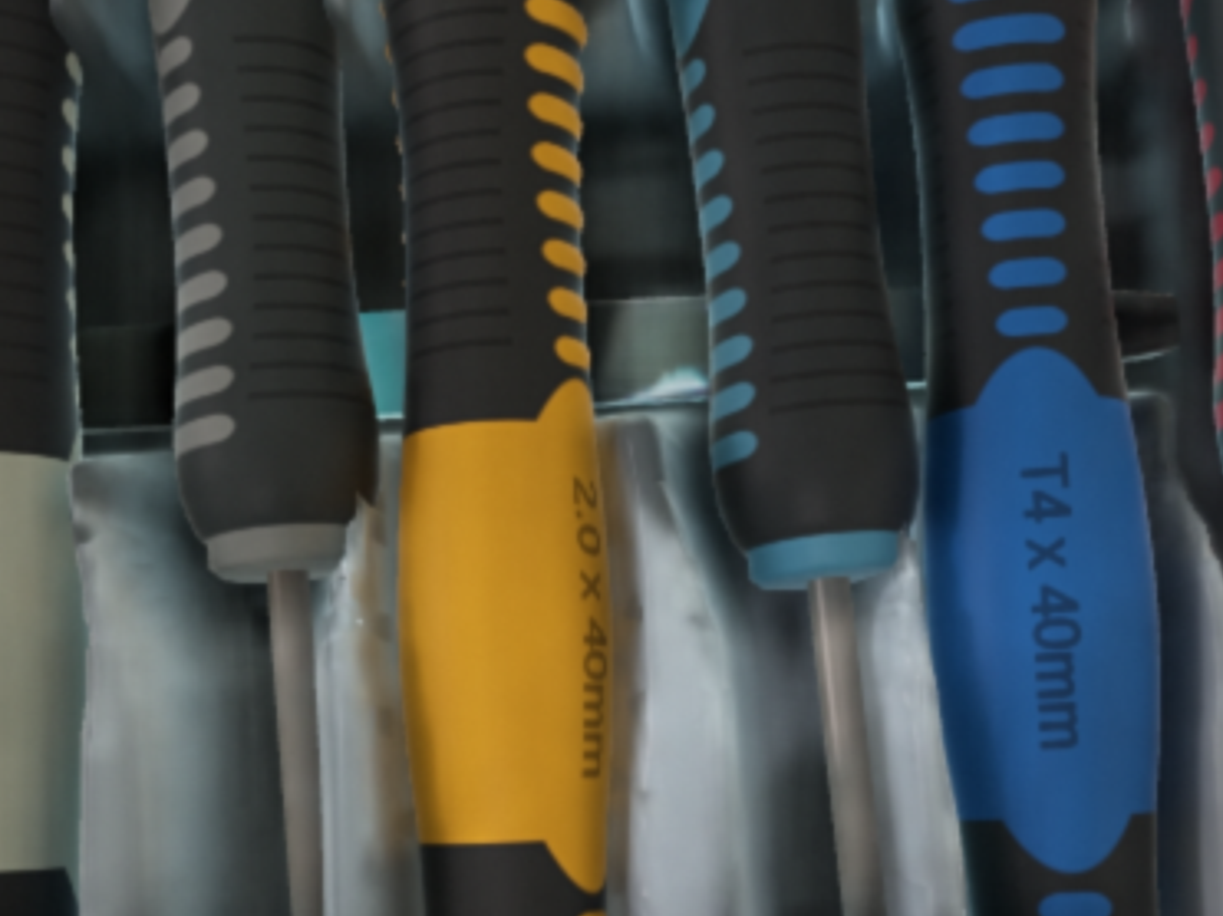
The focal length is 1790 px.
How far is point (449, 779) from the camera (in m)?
0.11
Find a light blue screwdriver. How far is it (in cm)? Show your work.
Position in the image: (776, 235)
Opposite edges: (705, 264), (879, 245)
Size in pixels = sqrt((879 - 705)**2 + (264 - 245)**2) = 175 px
Real size ~ 1.1 cm
Depth = focal length * real size / size in pixels = 1790 * 1.1 / 175 = 11.3 cm
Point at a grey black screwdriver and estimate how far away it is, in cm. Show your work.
Position in the image: (308, 423)
Opposite edges: (178, 282), (351, 269)
Size in pixels = sqrt((351 - 178)**2 + (282 - 269)**2) = 173 px
Real size ~ 1.1 cm
Depth = focal length * real size / size in pixels = 1790 * 1.1 / 173 = 11.4 cm
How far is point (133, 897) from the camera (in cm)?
10.6
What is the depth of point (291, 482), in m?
0.11
